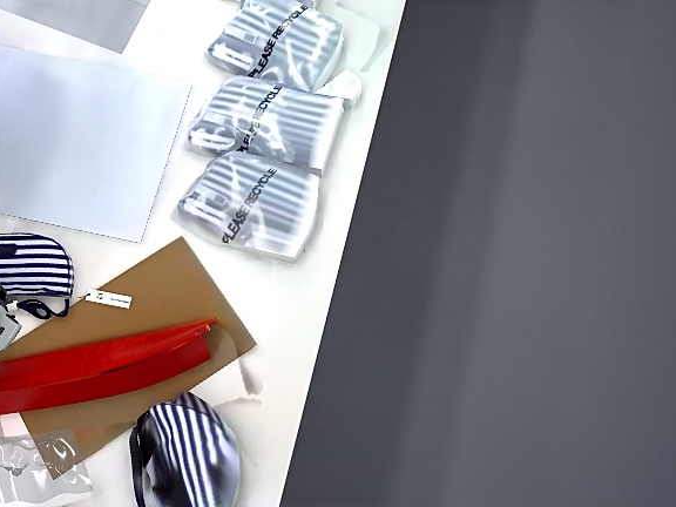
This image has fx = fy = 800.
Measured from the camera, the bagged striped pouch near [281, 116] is 2.06m away.
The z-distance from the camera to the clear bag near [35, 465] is 1.80m.
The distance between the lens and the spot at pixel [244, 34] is 2.15m.
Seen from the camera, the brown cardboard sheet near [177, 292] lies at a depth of 1.99m.
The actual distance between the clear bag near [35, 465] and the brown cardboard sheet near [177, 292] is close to 0.52m.
